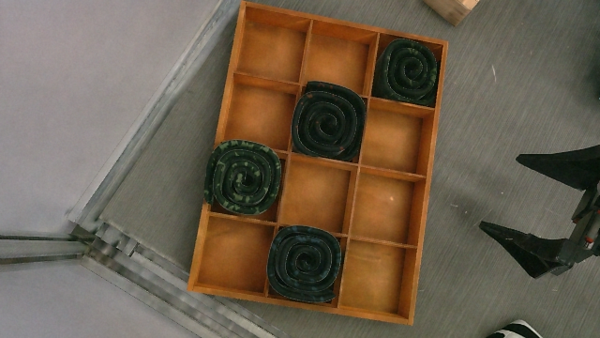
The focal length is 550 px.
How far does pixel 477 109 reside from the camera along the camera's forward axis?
0.727 m

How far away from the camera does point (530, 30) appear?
0.750 meters

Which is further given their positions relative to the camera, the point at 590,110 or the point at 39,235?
the point at 590,110

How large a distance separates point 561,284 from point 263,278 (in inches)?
15.09

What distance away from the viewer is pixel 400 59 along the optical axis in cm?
69.0

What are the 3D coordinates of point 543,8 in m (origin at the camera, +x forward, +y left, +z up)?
(0.756, -0.336, 0.221)

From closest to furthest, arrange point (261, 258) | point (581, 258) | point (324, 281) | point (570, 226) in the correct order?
point (581, 258), point (324, 281), point (261, 258), point (570, 226)

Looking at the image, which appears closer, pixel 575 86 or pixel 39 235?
pixel 39 235

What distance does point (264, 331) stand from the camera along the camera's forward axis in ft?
2.206

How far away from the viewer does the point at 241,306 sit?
0.674 meters

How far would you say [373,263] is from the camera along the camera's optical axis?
68.0 centimetres

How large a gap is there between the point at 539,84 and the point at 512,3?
118 millimetres

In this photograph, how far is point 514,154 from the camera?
72.4 cm

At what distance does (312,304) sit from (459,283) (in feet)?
0.660

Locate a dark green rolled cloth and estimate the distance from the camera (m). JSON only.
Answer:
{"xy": [422, 76], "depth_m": 0.674}

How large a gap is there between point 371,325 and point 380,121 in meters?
0.256

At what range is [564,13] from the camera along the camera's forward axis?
759mm

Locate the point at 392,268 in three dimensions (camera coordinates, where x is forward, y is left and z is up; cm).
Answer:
(68.1, -11.5, -12.4)
